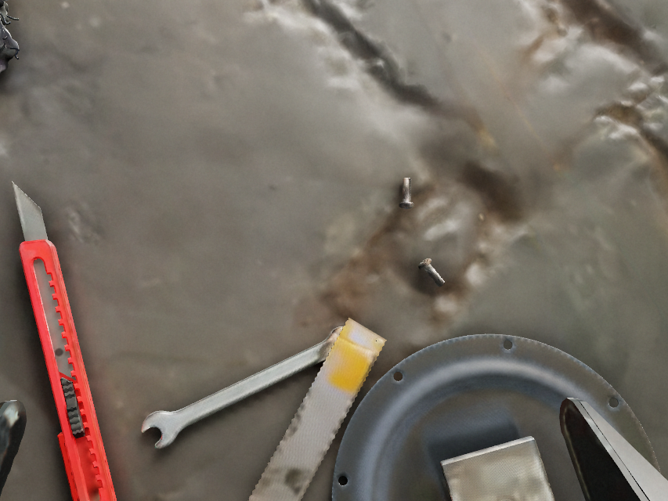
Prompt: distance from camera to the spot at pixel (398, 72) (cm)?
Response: 26.5

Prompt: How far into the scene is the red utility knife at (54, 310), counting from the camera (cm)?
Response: 21.1

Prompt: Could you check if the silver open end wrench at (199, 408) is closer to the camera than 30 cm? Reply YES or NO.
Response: YES

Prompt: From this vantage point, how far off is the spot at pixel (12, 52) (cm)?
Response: 21.2

